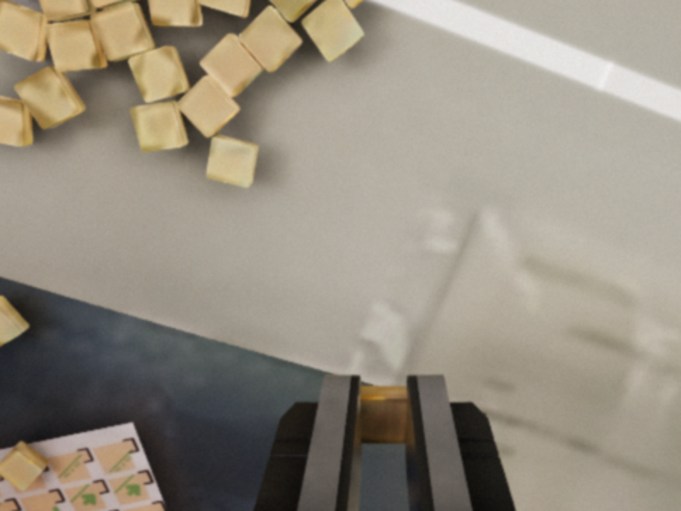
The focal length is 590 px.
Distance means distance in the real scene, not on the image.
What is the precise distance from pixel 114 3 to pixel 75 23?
1.0cm

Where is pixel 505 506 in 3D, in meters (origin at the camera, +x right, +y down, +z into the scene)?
(0.024, 0.036, 0.082)

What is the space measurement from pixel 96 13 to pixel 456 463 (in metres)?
0.124

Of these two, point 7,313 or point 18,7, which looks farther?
point 7,313

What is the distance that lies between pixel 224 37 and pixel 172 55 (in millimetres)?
13

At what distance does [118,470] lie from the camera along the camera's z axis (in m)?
0.184

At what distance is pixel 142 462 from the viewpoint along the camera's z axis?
0.183 m

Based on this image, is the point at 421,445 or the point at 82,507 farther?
the point at 82,507

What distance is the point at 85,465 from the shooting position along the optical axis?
18.4 centimetres

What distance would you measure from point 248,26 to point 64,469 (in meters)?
0.141

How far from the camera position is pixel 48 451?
0.183m

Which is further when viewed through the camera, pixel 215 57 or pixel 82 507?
pixel 82 507

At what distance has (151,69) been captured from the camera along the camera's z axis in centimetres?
14.3

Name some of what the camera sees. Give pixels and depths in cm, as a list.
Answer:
- tan block (162,71): 14.3 cm

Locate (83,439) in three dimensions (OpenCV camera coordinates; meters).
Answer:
(-0.076, 0.055, 0.181)

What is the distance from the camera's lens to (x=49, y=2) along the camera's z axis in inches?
5.49

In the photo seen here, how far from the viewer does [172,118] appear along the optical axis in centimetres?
14.6

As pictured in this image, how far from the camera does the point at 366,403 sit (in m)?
0.111
